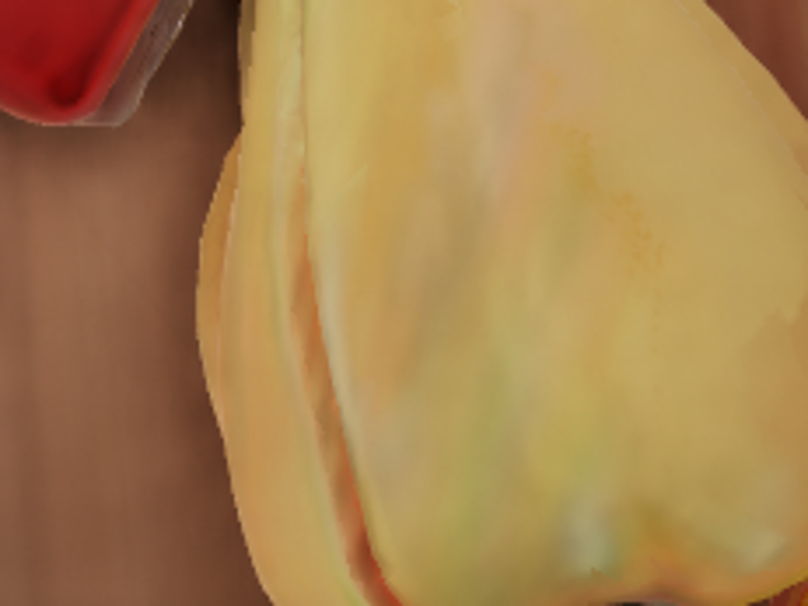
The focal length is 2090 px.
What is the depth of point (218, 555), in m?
0.18
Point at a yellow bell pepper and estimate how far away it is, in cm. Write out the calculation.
Location: (463, 26)
Edges: (220, 427), (745, 47)
Size in the image = √((745 - 220)² + (427 - 47)²) = 648 px
Actual size ≈ 4.9 cm
Distance = focal length × actual size / size in the image = 2090 × 4.9 / 648 = 15.8 cm
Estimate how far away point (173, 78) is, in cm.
18.2
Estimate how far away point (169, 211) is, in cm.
18.1
